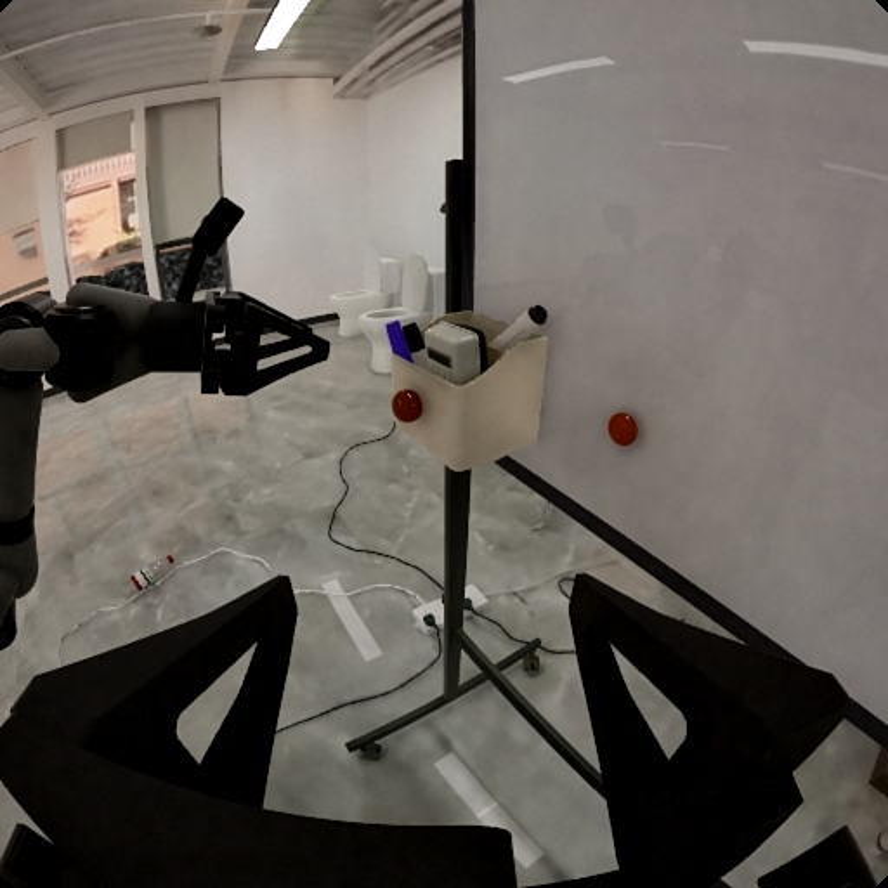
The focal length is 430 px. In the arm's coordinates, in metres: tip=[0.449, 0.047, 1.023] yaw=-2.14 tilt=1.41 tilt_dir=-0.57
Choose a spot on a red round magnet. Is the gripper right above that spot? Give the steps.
Red round magnet: at (403, 406)
Going straight down, the gripper lands at: (442, 859)
Error right in the picture ≈ -0.027 m
Error up in the picture ≈ 0.259 m
Picture right, in the arm's axes = (cos(yaw), sin(yaw)) = (cos(-2.14), sin(-2.14)) = (-0.539, -0.842)
Picture up, in the arm's axes = (-sin(yaw), cos(yaw)) = (0.842, -0.539)
Move = error right * picture right + error up * picture up = -0.027 * (-0.539, -0.842) + 0.259 * (0.842, -0.539) = (0.233, -0.117) m
New position = tip + move = (0.449, 0.047) + (0.233, -0.117) = (0.682, -0.070) m
Distance to move = sqrt(0.233^2 + (-0.117)^2) = 0.261 m
Lined up (within 0.02 m)? 0.261 >= 0.02, so no
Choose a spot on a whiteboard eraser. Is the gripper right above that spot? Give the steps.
Whiteboard eraser: at (457, 346)
Going straight down, the gripper lands at: (442, 859)
Error right in the picture ≈ 0.017 m
Error up in the picture ≈ 0.235 m
Picture right, in the arm's axes = (cos(yaw), sin(yaw)) = (cos(-2.14), sin(-2.14)) = (-0.539, -0.842)
Picture up, in the arm's axes = (-sin(yaw), cos(yaw)) = (0.842, -0.539)
Move = error right * picture right + error up * picture up = 0.017 * (-0.539, -0.842) + 0.235 * (0.842, -0.539) = (0.189, -0.141) m
New position = tip + move = (0.449, 0.047) + (0.189, -0.141) = (0.638, -0.094) m
Distance to move = sqrt(0.189^2 + (-0.141)^2) = 0.236 m
Lined up (within 0.02 m)? 0.236 >= 0.02, so no
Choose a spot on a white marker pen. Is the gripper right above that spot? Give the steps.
White marker pen: at (535, 319)
Going straight down, the gripper lands at: (442, 859)
Error right in the picture ≈ 0.079 m
Error up in the picture ≈ 0.250 m
Picture right, in the arm's axes = (cos(yaw), sin(yaw)) = (cos(-2.14), sin(-2.14)) = (-0.539, -0.842)
Picture up, in the arm's axes = (-sin(yaw), cos(yaw)) = (0.842, -0.539)
Move = error right * picture right + error up * picture up = 0.079 * (-0.539, -0.842) + 0.250 * (0.842, -0.539) = (0.168, -0.201) m
New position = tip + move = (0.449, 0.047) + (0.168, -0.201) = (0.617, -0.154) m
Distance to move = sqrt(0.168^2 + (-0.201)^2) = 0.262 m
Lined up (within 0.02 m)? 0.262 >= 0.02, so no
